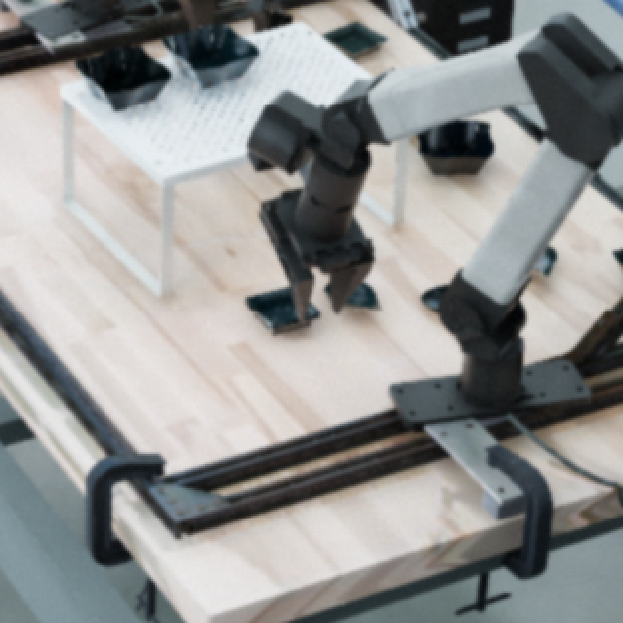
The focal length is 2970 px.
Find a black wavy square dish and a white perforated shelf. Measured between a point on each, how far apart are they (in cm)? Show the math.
Black wavy square dish: pixel (110, 72), depth ~ 327.8 cm
White perforated shelf: pixel (72, 90), depth ~ 327.0 cm
Difference in the image plane ~ 4.6 cm
Depth difference = 327.8 - 327.0 = 0.8 cm
Distance = sqrt(difference in the image plane**2 + depth difference**2) = sqrt(4.6**2 + 0.8**2) = 4.7 cm
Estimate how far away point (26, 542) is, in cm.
332.0
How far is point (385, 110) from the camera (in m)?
2.87
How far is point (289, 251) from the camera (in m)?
3.04
